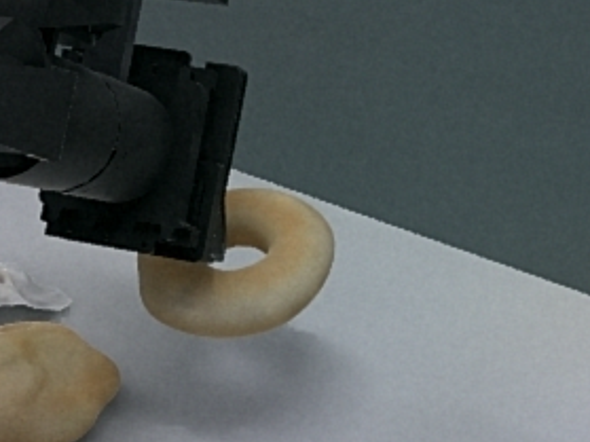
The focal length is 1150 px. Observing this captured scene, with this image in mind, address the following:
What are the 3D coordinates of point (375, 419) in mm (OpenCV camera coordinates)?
(49, 120, 695)

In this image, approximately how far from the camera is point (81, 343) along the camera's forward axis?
708 millimetres

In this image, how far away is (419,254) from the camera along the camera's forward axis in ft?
2.780

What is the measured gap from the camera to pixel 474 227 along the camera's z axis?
2.295 m

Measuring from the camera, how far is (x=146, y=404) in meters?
0.712

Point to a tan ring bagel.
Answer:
(166, 288)

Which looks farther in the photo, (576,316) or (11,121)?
(576,316)

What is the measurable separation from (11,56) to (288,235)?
245 millimetres

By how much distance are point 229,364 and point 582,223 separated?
1686 millimetres

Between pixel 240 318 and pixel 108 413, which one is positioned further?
pixel 108 413

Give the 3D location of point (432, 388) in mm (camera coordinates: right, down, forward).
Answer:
(86, 105, 719)

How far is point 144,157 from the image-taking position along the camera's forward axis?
537mm

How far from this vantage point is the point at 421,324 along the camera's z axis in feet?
2.542

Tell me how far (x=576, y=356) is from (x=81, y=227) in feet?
1.120

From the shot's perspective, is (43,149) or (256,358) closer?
(43,149)

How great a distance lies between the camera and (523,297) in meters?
0.800

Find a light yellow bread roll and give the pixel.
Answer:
(1, 385)

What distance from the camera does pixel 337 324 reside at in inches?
30.57

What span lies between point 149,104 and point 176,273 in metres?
0.107
